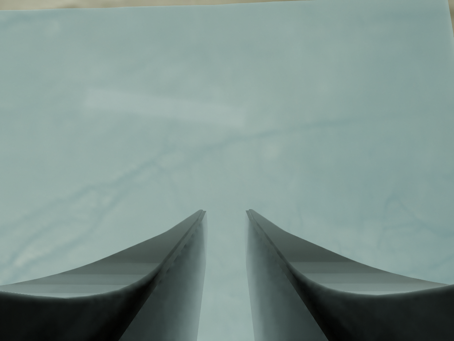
Q1. Relative to where the hand is now, is the point at column 42, row 0 left or right?
A1. left

Q2. how far is the point at column 221, row 2 in front of gripper along the direction its pointing
(in metres)
A2. ~0.193 m

Q3. What about the point at column 8, row 8, within 0.56 m of the jaw tips? Reply YES or NO.
A3. YES

Q4. I need the approach-axis distance from the fingertips to the point at column 42, row 0. (in metres)
A4. ~0.194 m

